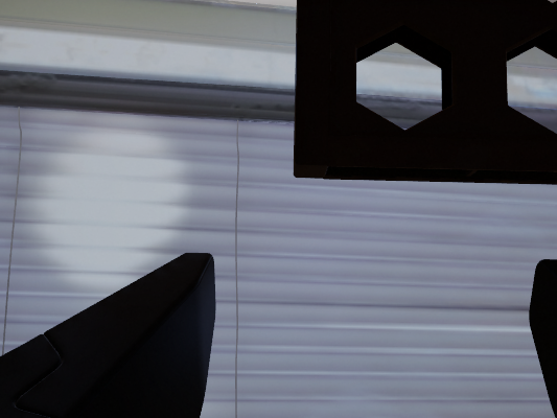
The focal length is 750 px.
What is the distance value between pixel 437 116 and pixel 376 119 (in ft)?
0.04

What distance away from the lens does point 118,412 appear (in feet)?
0.23

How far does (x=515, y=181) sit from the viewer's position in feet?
0.58

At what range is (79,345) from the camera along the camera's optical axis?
0.07 meters

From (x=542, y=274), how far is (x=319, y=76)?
8.1cm

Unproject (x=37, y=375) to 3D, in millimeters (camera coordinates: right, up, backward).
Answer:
(-21, -15, -66)

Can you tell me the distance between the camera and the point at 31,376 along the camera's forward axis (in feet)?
0.21

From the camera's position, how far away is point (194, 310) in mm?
92

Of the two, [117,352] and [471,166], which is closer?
[117,352]

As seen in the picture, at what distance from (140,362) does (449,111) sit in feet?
0.38

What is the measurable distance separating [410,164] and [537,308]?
2.59 inches

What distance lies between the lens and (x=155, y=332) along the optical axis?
0.08 metres

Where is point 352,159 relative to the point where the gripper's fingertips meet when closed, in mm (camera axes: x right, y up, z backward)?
(3, 23, -56)

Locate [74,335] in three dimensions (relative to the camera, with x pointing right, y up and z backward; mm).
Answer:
(-20, -13, -75)

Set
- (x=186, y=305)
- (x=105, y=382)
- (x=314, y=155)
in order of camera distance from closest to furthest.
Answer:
(x=105, y=382) → (x=186, y=305) → (x=314, y=155)

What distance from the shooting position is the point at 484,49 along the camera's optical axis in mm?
171

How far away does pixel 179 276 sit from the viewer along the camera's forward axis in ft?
0.31

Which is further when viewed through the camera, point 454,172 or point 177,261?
point 454,172

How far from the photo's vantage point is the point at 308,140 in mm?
166

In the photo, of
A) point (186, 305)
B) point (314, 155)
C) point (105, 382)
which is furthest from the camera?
point (314, 155)

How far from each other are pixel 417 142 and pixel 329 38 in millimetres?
31

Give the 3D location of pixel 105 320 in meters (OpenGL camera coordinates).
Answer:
(-0.018, -0.012, -0.079)

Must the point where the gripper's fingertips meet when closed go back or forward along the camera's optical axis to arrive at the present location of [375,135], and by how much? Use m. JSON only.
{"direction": "forward", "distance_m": 0.058}

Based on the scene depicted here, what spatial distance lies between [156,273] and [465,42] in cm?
10.6

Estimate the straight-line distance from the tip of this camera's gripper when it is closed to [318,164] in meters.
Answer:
0.06

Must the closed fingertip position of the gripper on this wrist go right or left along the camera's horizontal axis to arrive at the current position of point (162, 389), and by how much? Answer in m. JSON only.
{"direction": "left", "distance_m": 0.026}
